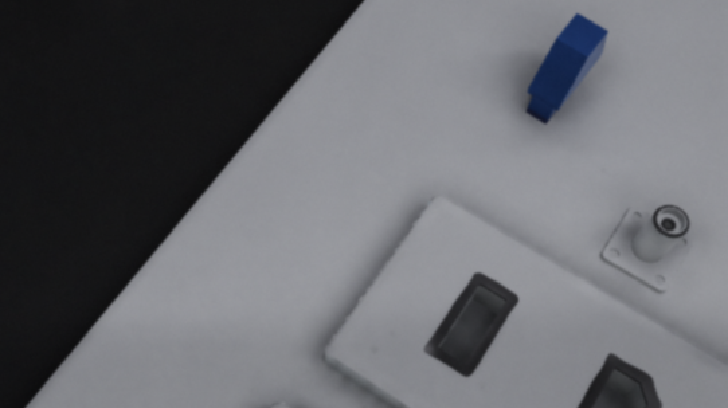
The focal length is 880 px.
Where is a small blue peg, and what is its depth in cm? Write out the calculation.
Location: (587, 36)
Edge pixels: (535, 118), (593, 22)
Size in pixels = sqrt((593 - 535)**2 + (118 - 22)**2) = 112 px
True size ~ 2.9 cm
Distance = focal length * true size / size in pixels = 880 * 2.9 / 112 = 22.8 cm
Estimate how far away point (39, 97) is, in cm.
24.5
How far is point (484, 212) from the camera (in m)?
0.22
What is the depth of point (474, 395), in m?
0.20
